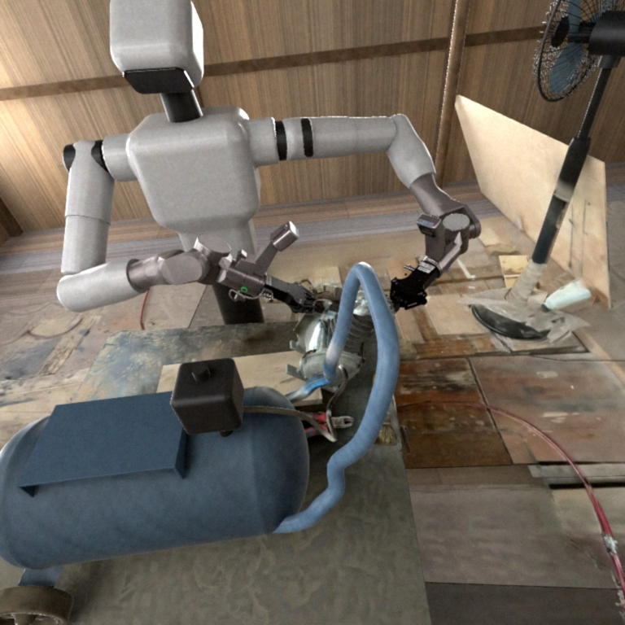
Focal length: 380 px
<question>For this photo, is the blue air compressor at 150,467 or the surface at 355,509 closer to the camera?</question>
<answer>the blue air compressor at 150,467</answer>
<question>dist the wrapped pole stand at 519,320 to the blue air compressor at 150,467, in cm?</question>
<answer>196.8 centimetres</answer>
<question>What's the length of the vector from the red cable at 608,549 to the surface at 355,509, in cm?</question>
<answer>107.9 centimetres</answer>
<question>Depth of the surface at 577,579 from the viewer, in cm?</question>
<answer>116.4 centimetres</answer>
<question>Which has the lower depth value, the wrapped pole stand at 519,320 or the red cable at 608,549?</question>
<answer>the red cable</answer>
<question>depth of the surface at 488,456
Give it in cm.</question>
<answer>148.1 centimetres</answer>
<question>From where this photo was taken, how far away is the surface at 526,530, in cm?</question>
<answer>127.8 centimetres</answer>
